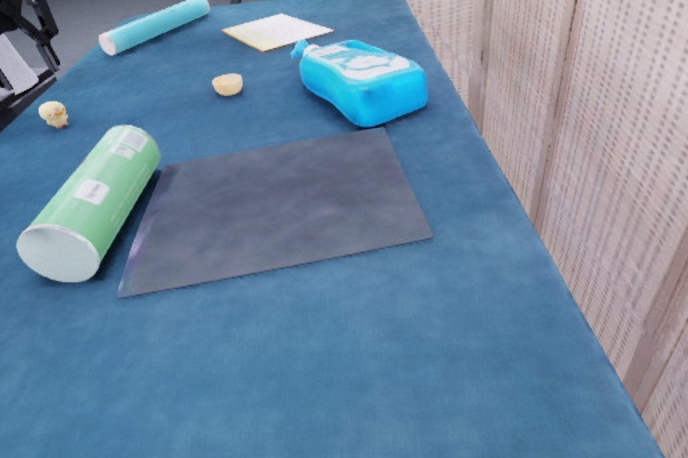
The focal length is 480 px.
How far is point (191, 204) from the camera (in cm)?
53.9
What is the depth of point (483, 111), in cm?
141.2
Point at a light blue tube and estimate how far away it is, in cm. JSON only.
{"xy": [194, 9], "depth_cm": 113.2}
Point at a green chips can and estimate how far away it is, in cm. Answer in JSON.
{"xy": [126, 175], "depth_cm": 50.9}
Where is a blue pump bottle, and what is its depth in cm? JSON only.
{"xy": [368, 85], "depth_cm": 61.3}
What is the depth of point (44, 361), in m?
0.386
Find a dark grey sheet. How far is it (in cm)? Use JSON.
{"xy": [186, 208], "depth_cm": 53.4}
